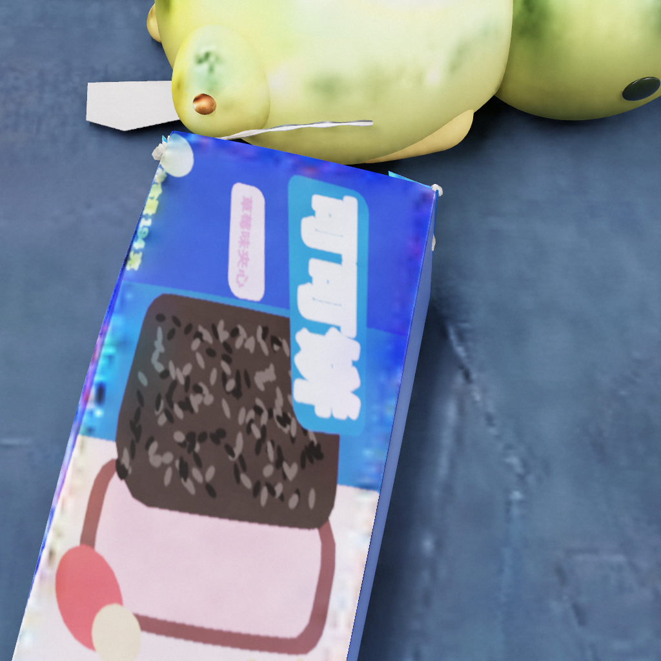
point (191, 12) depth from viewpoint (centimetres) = 79.0
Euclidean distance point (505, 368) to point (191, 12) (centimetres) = 15.8
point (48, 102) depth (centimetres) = 86.2
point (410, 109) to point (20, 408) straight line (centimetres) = 16.2
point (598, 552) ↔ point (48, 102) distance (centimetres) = 26.1
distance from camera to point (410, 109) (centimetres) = 79.2
